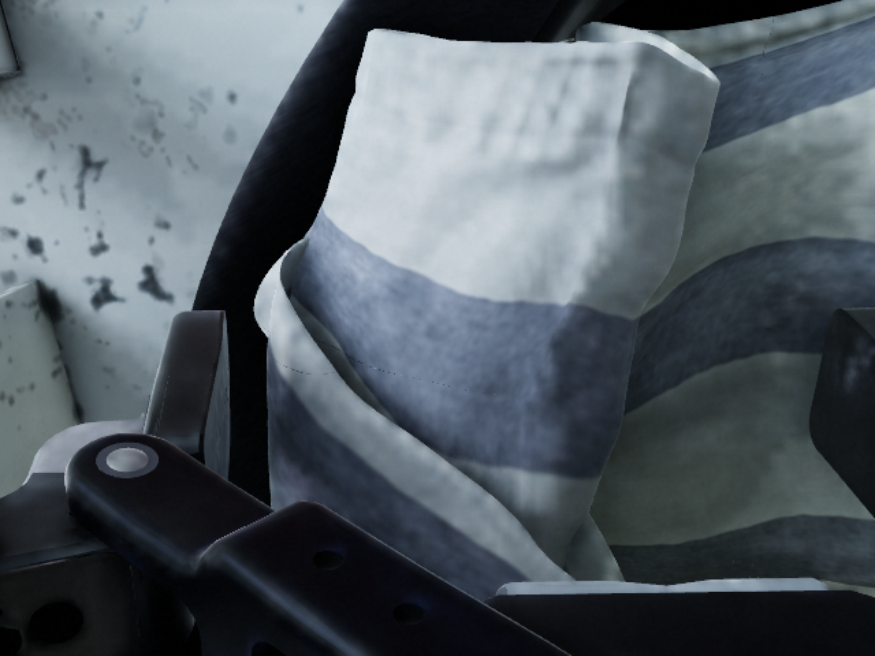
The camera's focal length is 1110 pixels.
Getting the fingertips onto point (283, 105) requires moving three centimetres left, three centimetres up and one centimetre forward.
Viewed through the wrist-mounted camera, point (73, 339) is displaced vertically from the gripper's boresight by seven centimetres down.
Counting only the direction the gripper points, point (73, 339) is ahead of the jaw tips by fifteen centimetres.
The lateral move that lines the hand up with point (73, 339) is ten centimetres left.
